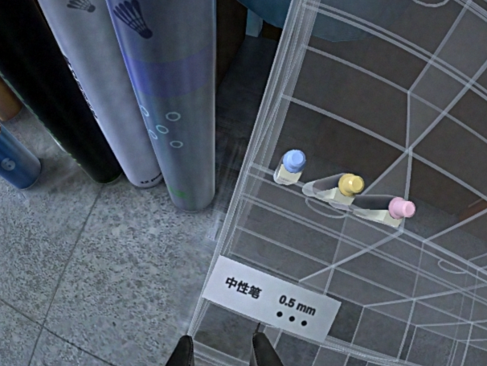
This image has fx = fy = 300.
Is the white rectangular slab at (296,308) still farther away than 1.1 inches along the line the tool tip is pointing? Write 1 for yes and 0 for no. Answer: 1
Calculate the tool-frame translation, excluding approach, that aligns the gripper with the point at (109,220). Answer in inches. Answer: left by 6.6 and down by 4.9
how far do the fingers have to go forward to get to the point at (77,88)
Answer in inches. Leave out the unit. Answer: 9.6
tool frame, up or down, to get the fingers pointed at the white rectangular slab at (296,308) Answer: down
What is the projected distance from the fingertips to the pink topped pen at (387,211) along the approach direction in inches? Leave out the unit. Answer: 1.3
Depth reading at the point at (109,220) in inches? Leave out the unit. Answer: 17.0
